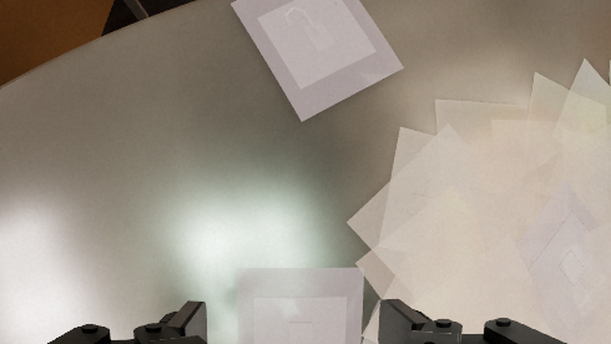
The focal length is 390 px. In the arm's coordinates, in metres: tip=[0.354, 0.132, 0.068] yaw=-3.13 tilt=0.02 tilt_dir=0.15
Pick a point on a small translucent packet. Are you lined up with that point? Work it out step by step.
Small translucent packet: pixel (352, 54)
Spot straight below the gripper: (293, 319)
Gap right in the picture ≈ 0.026 m
Gap up in the picture ≈ 0.115 m
Picture right, in the arm's axes = (cos(yaw), sin(yaw)) = (cos(-3.13), sin(-3.13)) = (-1.000, -0.012)
Picture up, in the arm's axes = (-sin(yaw), cos(yaw)) = (0.012, -1.000)
Move = gap right * picture right + gap up * picture up = 0.026 * (-1.000, -0.012) + 0.115 * (0.012, -1.000) = (-0.025, -0.115) m
Goal = tip + move = (0.354, 0.132) + (-0.025, -0.115) = (0.329, 0.017) m
Distance to move = sqrt((-0.025)^2 + (-0.115)^2) = 0.118 m
Lined up (within 0.02 m)? 0.118 >= 0.02, so no
